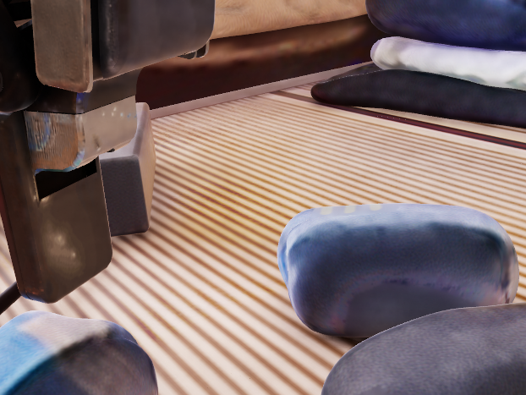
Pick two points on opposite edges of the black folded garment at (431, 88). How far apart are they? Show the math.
True span: about 3.3 cm
Opposite edges: (428, 115), (434, 73)
Span in the image = sqrt((434 - 428)^2 + (115 - 73)^2) = 42 px
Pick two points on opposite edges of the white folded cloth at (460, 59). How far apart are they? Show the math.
True span: about 2.6 cm
Opposite edges: (458, 78), (463, 46)
Span in the image = sqrt((463 - 458)^2 + (78 - 46)^2) = 32 px
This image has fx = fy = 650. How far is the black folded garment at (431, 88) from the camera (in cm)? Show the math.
Distance = focal length * true span / span in the image = 650 * 3.3 / 42 = 51.1 cm
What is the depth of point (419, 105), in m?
0.52
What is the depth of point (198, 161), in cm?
47.2
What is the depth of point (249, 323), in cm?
26.4
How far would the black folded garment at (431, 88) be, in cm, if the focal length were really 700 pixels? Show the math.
Distance = focal length * true span / span in the image = 700 * 3.3 / 42 = 55.0 cm
